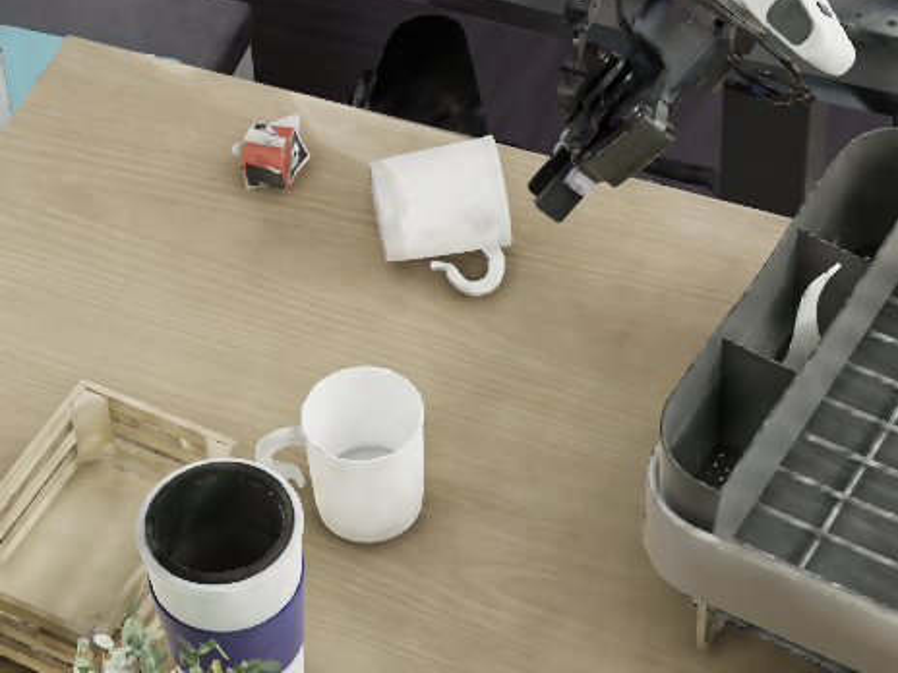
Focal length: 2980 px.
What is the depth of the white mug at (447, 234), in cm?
191.7
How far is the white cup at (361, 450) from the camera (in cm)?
184.8
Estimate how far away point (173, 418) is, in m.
1.775
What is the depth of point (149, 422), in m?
1.785
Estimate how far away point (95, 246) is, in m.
1.955
